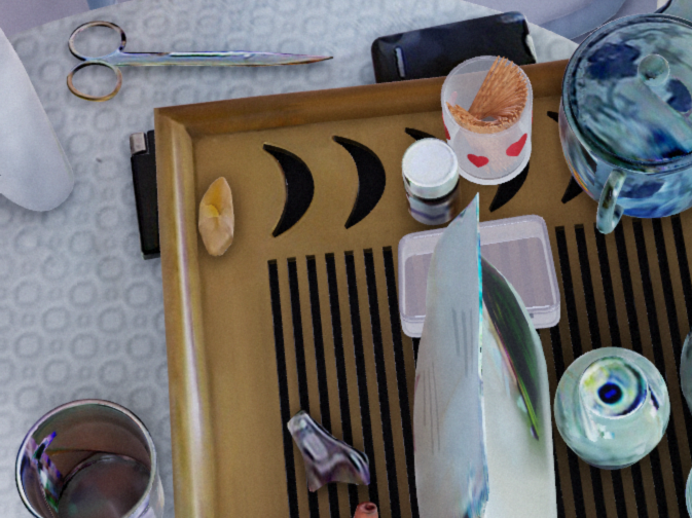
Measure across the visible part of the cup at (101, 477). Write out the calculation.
Physical span ≈ 7.1 cm
Endpoints: (18, 492), (159, 468)
Apparent span = √((159 - 18)² + (492 - 468)²) = 143 px
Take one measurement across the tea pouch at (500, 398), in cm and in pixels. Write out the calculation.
Physical span ≈ 6.4 cm
Endpoints: (414, 404), (548, 396)
Apparent span = √((548 - 414)² + (404 - 396)²) = 134 px
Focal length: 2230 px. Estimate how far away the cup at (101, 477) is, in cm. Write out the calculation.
Distance from the camera = focal length × physical span / apparent span = 2230 × 7.1 / 143 = 110.7 cm
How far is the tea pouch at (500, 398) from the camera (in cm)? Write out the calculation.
Distance from the camera = focal length × physical span / apparent span = 2230 × 6.4 / 134 = 106.5 cm
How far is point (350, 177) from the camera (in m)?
1.185
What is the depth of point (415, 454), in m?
1.054
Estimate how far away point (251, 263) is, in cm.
116.8
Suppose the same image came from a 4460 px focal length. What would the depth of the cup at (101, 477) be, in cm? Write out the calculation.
Distance from the camera = focal length × physical span / apparent span = 4460 × 7.1 / 143 = 221.4 cm
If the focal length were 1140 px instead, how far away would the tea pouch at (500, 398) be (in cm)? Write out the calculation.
Distance from the camera = focal length × physical span / apparent span = 1140 × 6.4 / 134 = 54.4 cm
